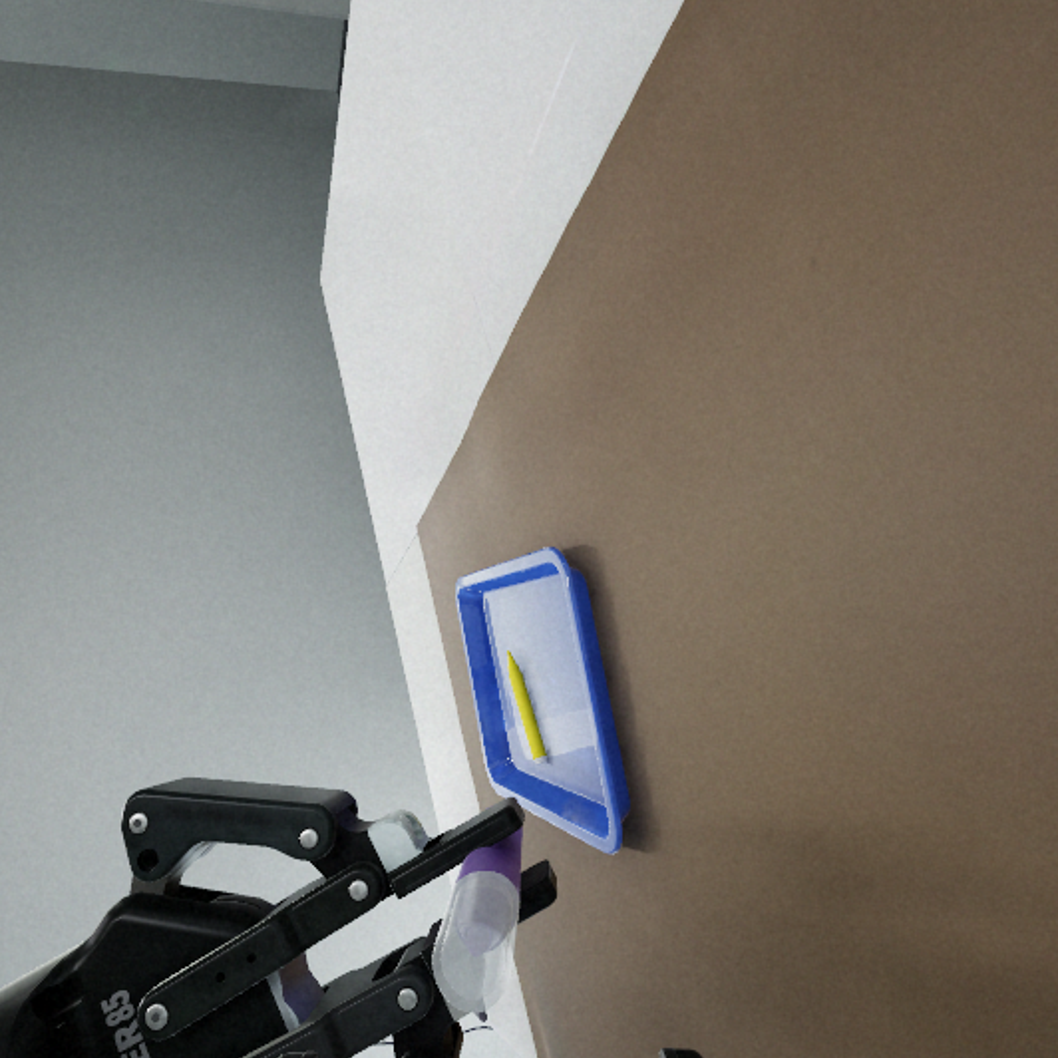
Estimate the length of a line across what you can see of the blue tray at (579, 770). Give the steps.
Actual span ≈ 26.5 cm
Edge pixels: (512, 559), (567, 833)
Apparent span = sqrt((567 - 512)^2 + (833 - 559)^2) = 279 px
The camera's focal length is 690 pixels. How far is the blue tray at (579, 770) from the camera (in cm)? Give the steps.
Distance from the camera = focal length * actual span / apparent span = 690 * 26.5 / 279 = 65.5 cm
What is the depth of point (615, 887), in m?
0.644
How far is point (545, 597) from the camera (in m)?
0.697
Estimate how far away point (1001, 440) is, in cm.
27.7
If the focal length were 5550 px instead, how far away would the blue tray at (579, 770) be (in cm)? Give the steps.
Distance from the camera = focal length * actual span / apparent span = 5550 * 26.5 / 279 = 527.2 cm
